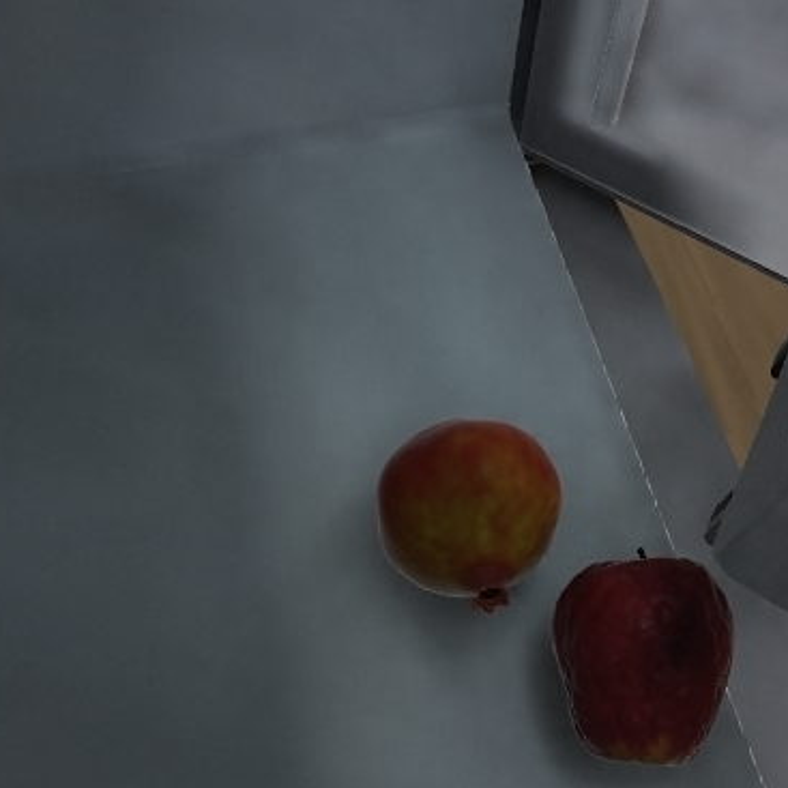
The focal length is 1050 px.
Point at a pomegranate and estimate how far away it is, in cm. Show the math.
Location: (473, 475)
Opposite edges: (425, 590), (508, 423)
Size in the image = √((508 - 425)² + (590 - 423)²) = 186 px
Actual size ≈ 7.2 cm
Distance from the camera = focal length × actual size / size in the image = 1050 × 7.2 / 186 = 40.6 cm
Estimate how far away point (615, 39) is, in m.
0.496
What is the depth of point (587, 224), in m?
0.614
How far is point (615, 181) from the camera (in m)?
0.589
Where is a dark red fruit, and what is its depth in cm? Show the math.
Location: (638, 632)
Opposite edges: (615, 761), (660, 556)
Size in the image = √((660 - 615)² + (761 - 556)²) = 210 px
Actual size ≈ 7.6 cm
Distance from the camera = focal length × actual size / size in the image = 1050 × 7.6 / 210 = 38.0 cm
